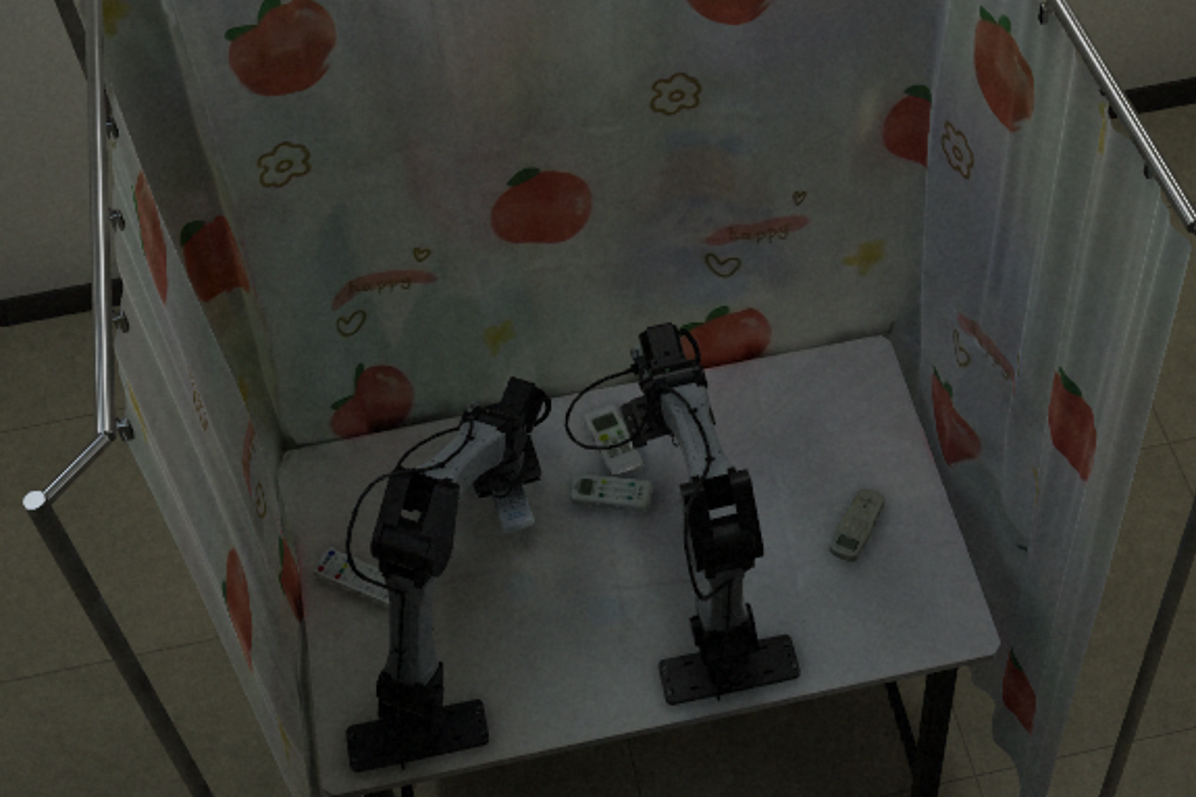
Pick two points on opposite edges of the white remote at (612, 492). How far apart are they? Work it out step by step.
Actual size ≈ 12.6 cm
Opposite edges: (570, 488), (650, 496)
Size in the image = √((650 - 570)² + (496 - 488)²) = 80 px
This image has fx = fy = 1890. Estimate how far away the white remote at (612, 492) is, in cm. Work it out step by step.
Depth = focal length × actual size / size in the image = 1890 × 12.6 / 80 = 297.7 cm
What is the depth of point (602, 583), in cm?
286.7
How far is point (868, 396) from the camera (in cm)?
306.0
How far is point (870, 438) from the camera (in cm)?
300.9
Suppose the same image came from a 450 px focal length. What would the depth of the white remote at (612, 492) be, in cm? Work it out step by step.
Depth = focal length × actual size / size in the image = 450 × 12.6 / 80 = 70.9 cm
